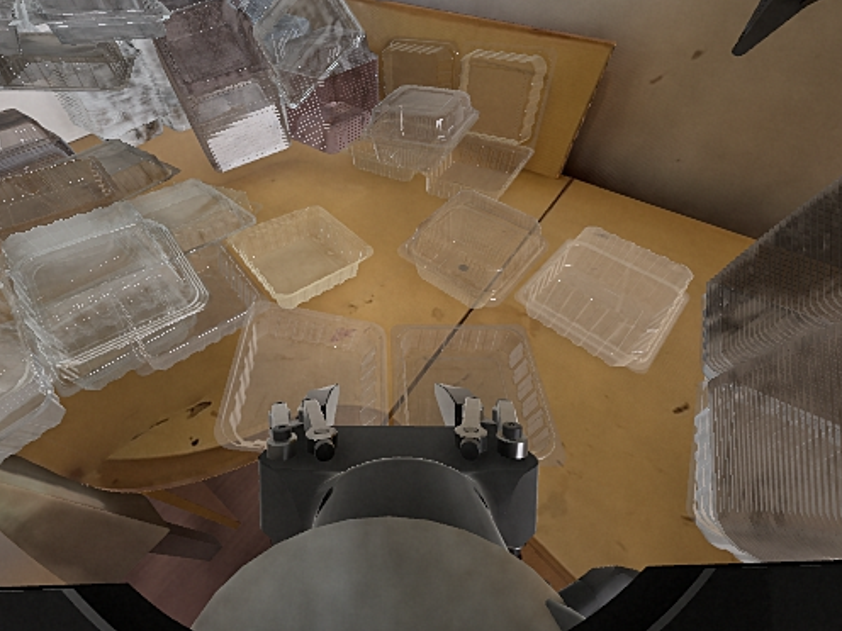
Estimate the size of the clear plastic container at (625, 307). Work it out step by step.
Real size ≈ 9.6 cm
Opposite edges: (574, 344), (634, 243)
Size in the image = √((634 - 574)² + (344 - 243)²) = 117 px
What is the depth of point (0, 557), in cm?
26.3
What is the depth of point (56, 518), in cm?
37.8
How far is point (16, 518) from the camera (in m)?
0.341
